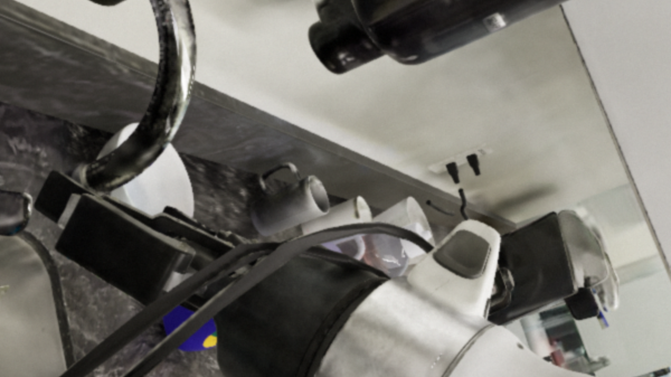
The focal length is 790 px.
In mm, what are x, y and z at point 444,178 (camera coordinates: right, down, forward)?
(217, -20, 1572)

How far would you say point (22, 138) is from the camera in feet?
2.290

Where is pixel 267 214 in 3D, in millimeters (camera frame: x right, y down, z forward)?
(-87, 33, 1028)

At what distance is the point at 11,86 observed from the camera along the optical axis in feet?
2.194

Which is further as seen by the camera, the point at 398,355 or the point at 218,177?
the point at 218,177

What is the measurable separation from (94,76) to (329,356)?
46.0cm

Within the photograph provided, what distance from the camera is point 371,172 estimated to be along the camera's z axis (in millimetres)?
1287

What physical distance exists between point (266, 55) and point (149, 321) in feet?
1.799

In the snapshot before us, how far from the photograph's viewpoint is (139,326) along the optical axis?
0.277m

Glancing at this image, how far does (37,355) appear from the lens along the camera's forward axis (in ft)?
2.246

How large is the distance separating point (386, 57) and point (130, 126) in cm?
30.1

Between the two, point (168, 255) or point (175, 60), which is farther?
point (175, 60)

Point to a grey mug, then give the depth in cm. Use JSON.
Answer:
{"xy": [270, 208], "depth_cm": 102.7}

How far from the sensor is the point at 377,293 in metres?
0.331

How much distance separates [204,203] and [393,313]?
64.9 centimetres

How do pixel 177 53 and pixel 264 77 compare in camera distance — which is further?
pixel 264 77

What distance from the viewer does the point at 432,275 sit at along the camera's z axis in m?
0.349

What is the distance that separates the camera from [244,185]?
1.060 m
